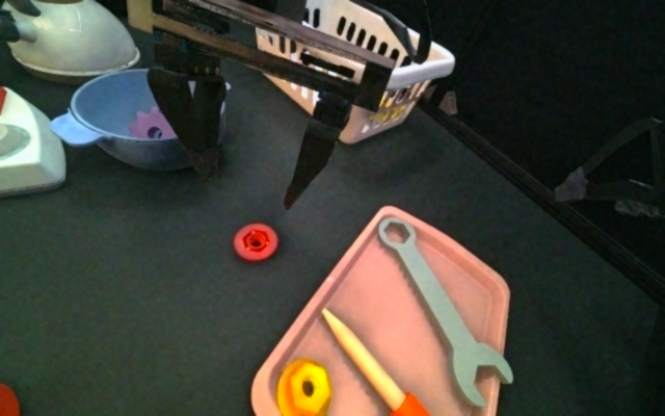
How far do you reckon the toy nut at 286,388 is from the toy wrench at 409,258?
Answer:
About 5.8 in.
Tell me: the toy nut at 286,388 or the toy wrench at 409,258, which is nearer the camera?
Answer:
The toy nut.
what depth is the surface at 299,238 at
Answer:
About 9.4 in.
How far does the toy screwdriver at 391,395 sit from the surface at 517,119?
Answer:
About 16.4 in.
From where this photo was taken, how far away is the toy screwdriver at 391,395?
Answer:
About 6.2 in.
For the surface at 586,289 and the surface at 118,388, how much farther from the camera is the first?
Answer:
About 5.4 in.
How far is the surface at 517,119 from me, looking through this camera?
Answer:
About 14.8 in.
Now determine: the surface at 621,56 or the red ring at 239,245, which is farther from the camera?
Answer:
The surface at 621,56.
